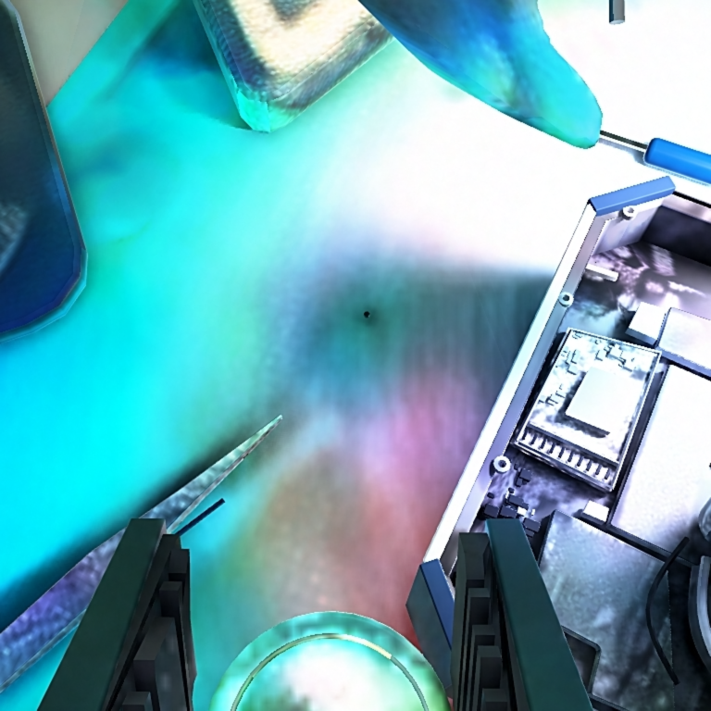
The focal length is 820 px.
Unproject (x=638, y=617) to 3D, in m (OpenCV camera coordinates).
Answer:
(0.057, 0.053, 0.166)

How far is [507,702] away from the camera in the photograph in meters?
0.074

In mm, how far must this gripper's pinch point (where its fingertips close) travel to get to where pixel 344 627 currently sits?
8

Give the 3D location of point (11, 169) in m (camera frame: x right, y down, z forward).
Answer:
(-0.103, -0.056, 0.245)

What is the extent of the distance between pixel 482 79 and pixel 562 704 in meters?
0.077

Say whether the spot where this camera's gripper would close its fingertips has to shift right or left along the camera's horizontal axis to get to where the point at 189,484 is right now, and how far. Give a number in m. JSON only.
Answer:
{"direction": "left", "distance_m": 0.037}

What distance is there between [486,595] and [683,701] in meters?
0.102

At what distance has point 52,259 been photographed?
0.758 feet

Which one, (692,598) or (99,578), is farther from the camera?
(99,578)

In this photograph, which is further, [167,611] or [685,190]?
[685,190]

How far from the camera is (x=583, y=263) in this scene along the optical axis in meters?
0.188

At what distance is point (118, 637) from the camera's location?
8.0cm

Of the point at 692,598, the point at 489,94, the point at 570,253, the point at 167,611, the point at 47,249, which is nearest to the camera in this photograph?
the point at 167,611

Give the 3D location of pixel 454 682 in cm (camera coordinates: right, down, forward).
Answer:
(1.2, 4.1, 10.2)

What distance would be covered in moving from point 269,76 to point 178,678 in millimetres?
203

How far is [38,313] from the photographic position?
8.81 inches

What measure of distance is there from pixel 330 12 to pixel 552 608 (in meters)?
0.226

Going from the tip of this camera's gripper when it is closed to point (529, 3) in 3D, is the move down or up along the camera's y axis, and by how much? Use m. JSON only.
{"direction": "up", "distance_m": 0.080}

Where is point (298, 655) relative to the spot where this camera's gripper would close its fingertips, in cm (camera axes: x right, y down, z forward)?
(-0.4, 1.0, 0.8)

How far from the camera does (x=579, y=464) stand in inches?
7.10

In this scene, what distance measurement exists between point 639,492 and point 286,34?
0.175 m

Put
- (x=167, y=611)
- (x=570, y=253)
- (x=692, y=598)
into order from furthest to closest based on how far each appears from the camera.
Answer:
(x=570, y=253)
(x=692, y=598)
(x=167, y=611)

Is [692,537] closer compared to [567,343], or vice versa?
[692,537]

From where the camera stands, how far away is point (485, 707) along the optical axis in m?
0.075

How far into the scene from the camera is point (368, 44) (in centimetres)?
26.5

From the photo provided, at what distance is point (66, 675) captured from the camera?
0.076m
